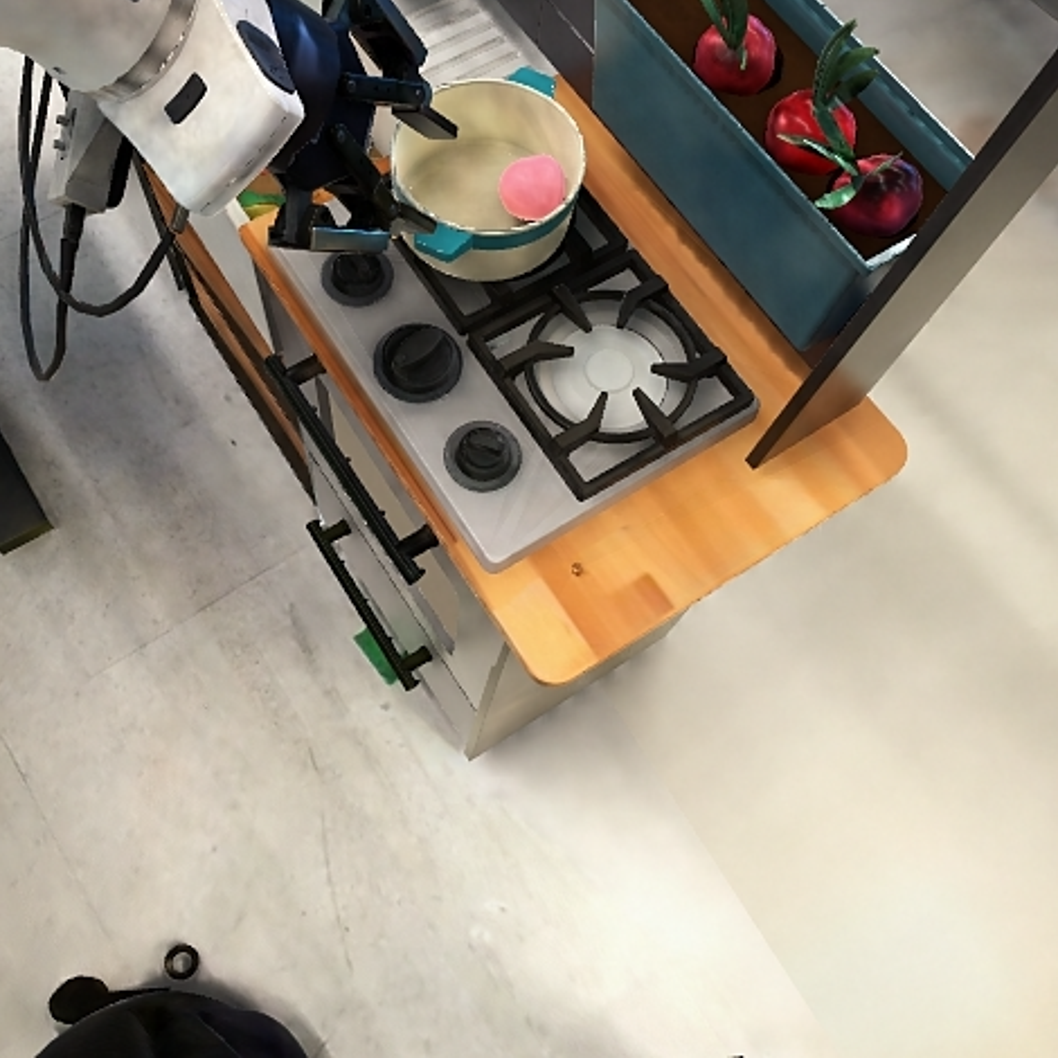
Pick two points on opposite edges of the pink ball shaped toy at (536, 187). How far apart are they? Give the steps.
Real size: about 4.2 cm
Edges: (500, 187), (564, 187)
Size in pixels = 564 - 500 = 64 px
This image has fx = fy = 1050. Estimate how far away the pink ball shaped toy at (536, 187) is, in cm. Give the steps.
Depth = focal length * real size / size in pixels = 1050 * 4.2 / 64 = 68.9 cm
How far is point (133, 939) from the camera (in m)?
1.099
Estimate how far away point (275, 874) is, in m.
1.127
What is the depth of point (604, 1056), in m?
1.068
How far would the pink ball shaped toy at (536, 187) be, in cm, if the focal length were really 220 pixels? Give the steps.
Depth = focal length * real size / size in pixels = 220 * 4.2 / 64 = 14.4 cm
